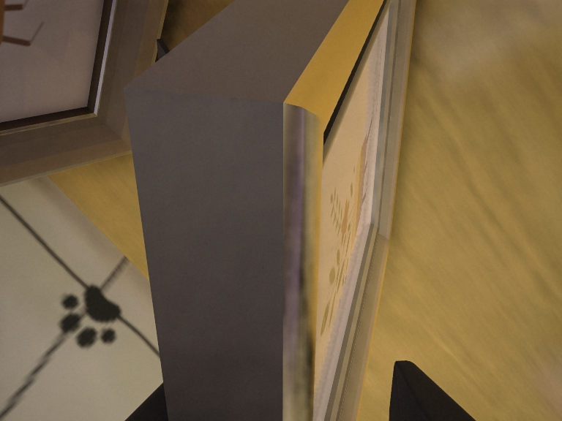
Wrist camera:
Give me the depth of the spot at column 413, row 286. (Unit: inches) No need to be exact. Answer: About 12 in
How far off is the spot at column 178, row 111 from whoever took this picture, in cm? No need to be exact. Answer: About 6 cm
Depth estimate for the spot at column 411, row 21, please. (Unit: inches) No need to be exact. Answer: About 9 in
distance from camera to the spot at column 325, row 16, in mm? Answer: About 79 mm
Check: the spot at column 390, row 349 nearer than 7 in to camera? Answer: No
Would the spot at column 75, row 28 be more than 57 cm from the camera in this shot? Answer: No
